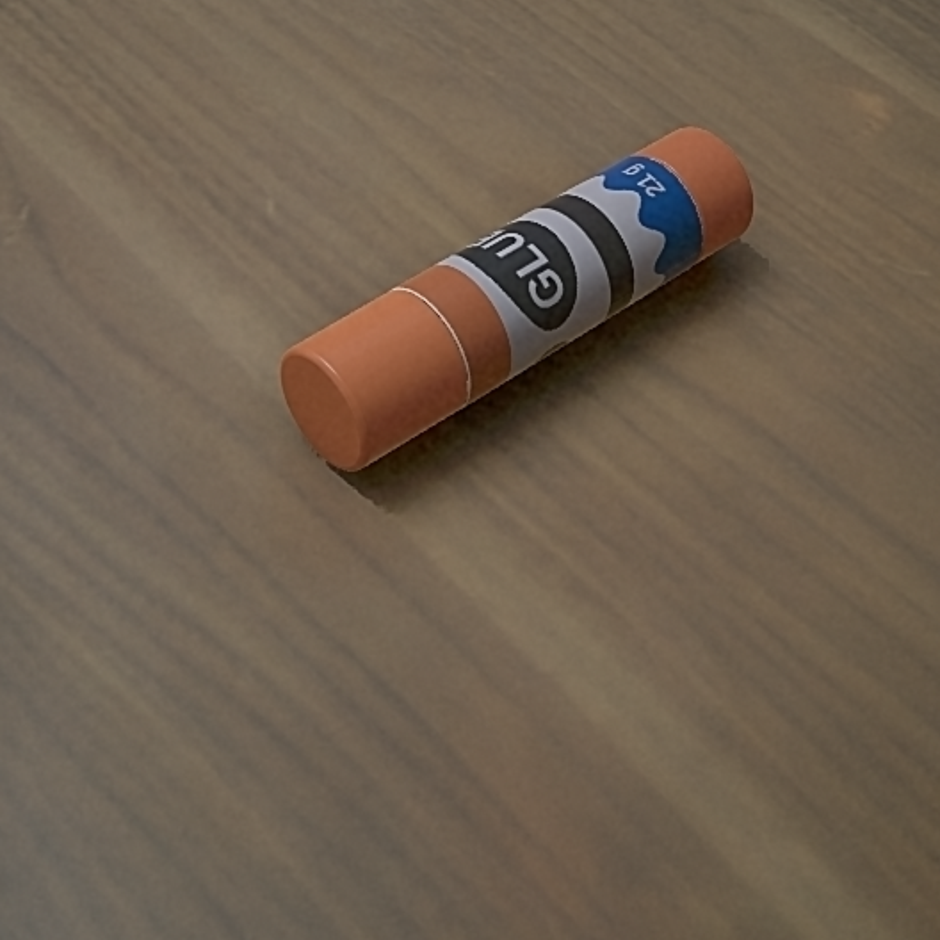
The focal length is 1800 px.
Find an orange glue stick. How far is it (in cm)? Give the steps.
Position in the image: (607, 262)
Edges: (551, 199), (617, 313)
Size in the image = √((617 − 551)² + (313 − 199)²) = 132 px
True size ≈ 2.6 cm
Depth = focal length × true size / size in the image = 1800 × 2.6 / 132 = 35.5 cm
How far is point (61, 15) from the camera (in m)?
0.43
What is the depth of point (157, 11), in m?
0.43
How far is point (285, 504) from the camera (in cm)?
33.1
